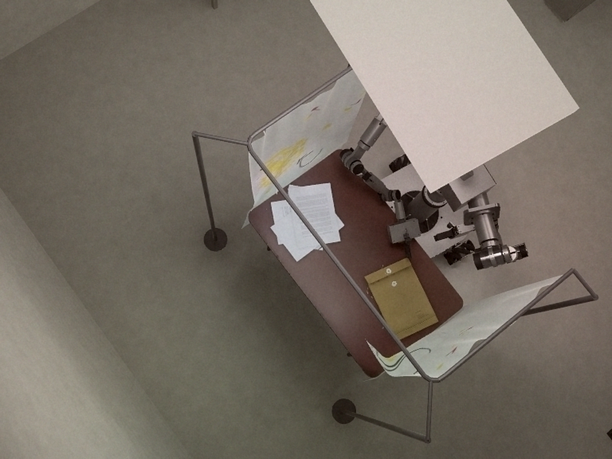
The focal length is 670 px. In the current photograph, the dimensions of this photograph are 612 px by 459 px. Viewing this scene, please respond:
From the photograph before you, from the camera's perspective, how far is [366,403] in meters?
3.81

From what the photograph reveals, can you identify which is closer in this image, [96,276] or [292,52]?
[96,276]

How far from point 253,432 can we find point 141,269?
112.0cm

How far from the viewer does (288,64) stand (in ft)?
13.84

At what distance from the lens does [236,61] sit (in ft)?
13.75

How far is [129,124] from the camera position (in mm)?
4038

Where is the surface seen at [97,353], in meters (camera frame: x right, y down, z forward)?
(-0.984, 0.585, 3.154)

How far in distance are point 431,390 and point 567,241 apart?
2419mm

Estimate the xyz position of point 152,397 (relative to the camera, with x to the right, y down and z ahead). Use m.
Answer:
(-0.853, 0.933, 3.713)

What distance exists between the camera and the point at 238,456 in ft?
12.10

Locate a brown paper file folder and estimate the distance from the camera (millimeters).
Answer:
(397, 292), 3201 millimeters

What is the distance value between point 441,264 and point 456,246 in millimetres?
199

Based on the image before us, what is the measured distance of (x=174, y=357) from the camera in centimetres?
377.0

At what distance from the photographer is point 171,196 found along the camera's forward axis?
396.7cm

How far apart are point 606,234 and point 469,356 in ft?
8.13

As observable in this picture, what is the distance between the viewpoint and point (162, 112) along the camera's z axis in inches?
160.38

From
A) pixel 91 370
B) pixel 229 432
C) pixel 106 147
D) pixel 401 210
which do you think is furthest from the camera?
pixel 106 147

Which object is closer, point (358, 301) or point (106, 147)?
point (358, 301)
